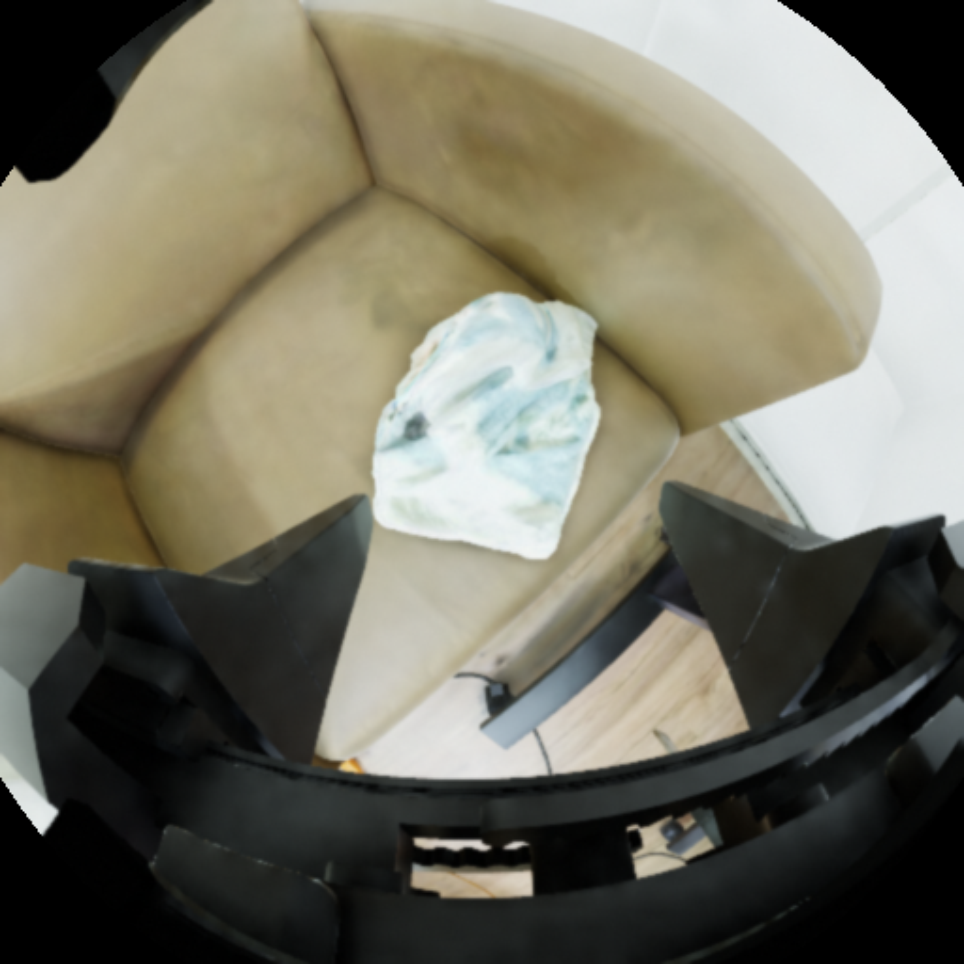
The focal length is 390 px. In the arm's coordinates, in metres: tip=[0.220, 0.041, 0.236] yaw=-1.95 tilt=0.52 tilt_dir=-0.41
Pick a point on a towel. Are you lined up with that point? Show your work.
Towel: at (471, 464)
Spot straight below the gripper: (493, 506)
Offset right in the picture ~ -0.017 m
Offset up in the picture ~ 0.035 m
Picture right, in the arm's axes = (cos(yaw), sin(yaw)) = (cos(-1.95), sin(-1.95)) = (-0.370, -0.929)
Picture up, in the arm's axes = (-sin(yaw), cos(yaw)) = (0.929, -0.370)
Move = offset right * picture right + offset up * picture up = -0.017 * (-0.370, -0.929) + 0.035 * (0.929, -0.370) = (0.039, 0.003) m
Target = tip + move = (0.220, 0.041) + (0.039, 0.003) = (0.259, 0.044) m
Distance to move = sqrt(0.039**2 + 0.003**2) = 0.039 m
Lined up (within 0.02 m)? 0.039 >= 0.02, so no
